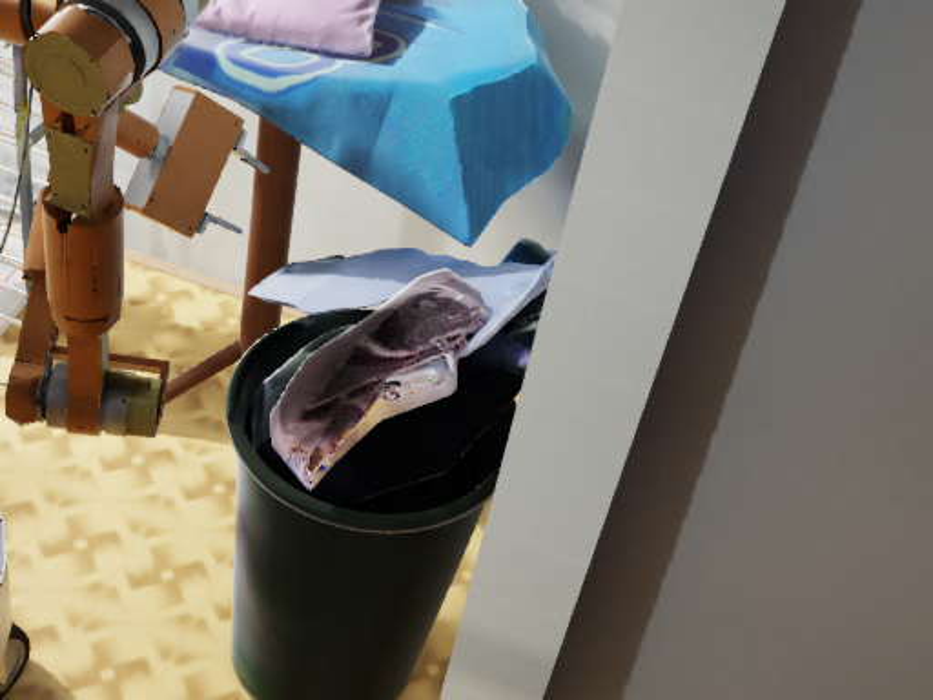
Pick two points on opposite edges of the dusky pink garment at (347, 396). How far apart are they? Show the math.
Actual size ≈ 31.0 cm
Edges: (275, 449), (482, 300)
Size in the image = √((482 − 275)² + (449 − 300)²) = 255 px
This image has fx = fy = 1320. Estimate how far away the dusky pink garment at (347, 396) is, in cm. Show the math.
Depth = focal length × actual size ÷ size in the image = 1320 × 31.0 ÷ 255 = 160.5 cm
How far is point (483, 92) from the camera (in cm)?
178.5
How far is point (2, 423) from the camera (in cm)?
234.8
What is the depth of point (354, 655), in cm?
186.6
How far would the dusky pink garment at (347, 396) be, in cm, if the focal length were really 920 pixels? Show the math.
Depth = focal length × actual size ÷ size in the image = 920 × 31.0 ÷ 255 = 111.8 cm
